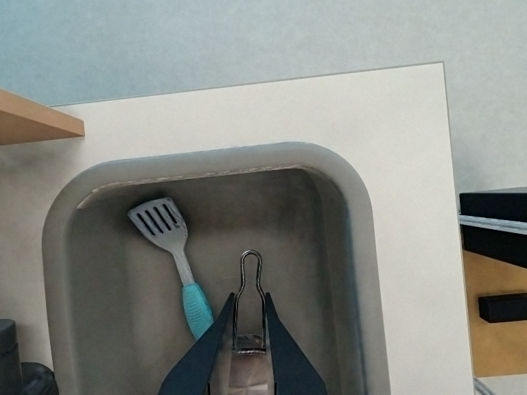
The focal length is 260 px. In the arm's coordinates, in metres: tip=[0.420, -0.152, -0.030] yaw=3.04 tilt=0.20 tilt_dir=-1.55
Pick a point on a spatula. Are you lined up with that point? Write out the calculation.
Spatula: pixel (191, 300)
Spot straight below the gripper: (254, 283)
Gap right in the picture ~ -0.049 m
Gap up in the picture ~ -0.010 m
Picture right, in the arm's axes = (cos(yaw), sin(yaw)) = (cos(3.04), sin(3.04)) = (-0.995, 0.101)
Picture up, in the arm's axes = (-sin(yaw), cos(yaw)) = (-0.101, -0.995)
Move = gap right * picture right + gap up * picture up = -0.049 * (-0.995, 0.101) + (-0.010) * (-0.101, -0.995) = (0.050, 0.005) m
Goal = tip + move = (0.420, -0.152) + (0.050, 0.005) = (0.470, -0.147) m
Length of the move = sqrt(0.050**2 + 0.005**2) = 0.050 m
Lined up (within 0.02 m)? 0.050 >= 0.02, so no
